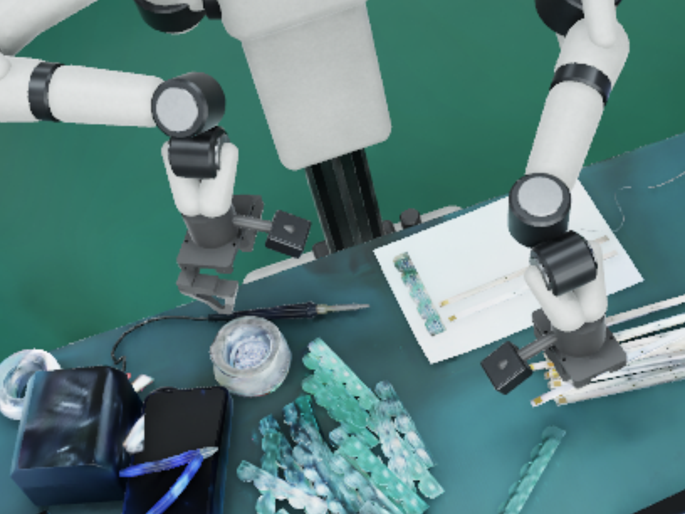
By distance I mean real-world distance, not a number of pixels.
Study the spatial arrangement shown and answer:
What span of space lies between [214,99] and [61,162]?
175.1 centimetres

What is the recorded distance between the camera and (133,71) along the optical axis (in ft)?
10.024

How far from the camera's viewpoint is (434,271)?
157.2cm

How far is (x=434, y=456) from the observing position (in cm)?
141.5

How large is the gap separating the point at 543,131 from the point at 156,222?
1.585m

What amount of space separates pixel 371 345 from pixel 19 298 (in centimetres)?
137.1

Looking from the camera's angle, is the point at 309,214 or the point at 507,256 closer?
the point at 507,256

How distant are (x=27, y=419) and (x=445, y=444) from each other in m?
0.499

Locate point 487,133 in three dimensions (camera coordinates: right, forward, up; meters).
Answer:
(0.327, 2.713, 0.278)

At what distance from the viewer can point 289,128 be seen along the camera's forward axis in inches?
65.91

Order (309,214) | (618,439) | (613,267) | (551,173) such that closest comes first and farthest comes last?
(551,173)
(618,439)
(613,267)
(309,214)

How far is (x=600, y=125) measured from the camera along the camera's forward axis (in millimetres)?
2669

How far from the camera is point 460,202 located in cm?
260.7

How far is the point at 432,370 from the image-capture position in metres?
1.486

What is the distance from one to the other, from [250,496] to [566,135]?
560mm

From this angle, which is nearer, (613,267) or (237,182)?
(613,267)

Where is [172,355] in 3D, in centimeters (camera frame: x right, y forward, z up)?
(-22.3, 156.9, -12.8)

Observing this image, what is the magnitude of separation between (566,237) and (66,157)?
1.912m

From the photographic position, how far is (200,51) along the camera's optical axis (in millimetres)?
3055

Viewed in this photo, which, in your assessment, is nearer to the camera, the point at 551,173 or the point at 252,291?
the point at 551,173

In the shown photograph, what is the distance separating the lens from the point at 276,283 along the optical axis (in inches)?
63.40

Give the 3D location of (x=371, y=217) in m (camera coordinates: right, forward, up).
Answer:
(0.050, 2.045, 0.067)

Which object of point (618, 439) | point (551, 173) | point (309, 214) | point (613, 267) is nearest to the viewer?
point (551, 173)
